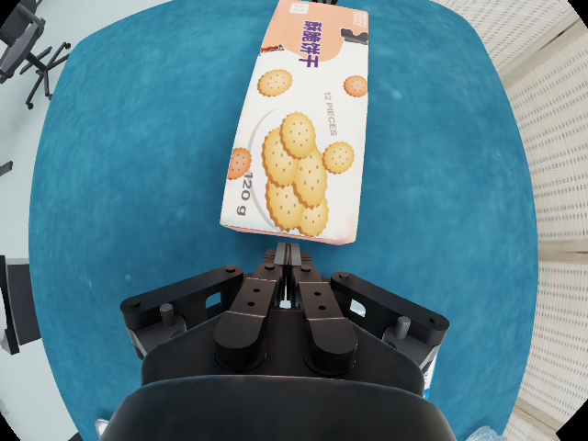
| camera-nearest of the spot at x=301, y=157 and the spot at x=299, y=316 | the spot at x=299, y=316 |
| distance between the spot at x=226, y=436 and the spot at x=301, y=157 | 14.9 cm |
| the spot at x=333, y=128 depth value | 15.4 cm |
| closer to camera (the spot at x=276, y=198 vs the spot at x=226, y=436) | the spot at x=226, y=436 |
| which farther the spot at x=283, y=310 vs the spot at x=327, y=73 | the spot at x=327, y=73 |
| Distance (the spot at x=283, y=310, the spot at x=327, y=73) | 16.5 cm |
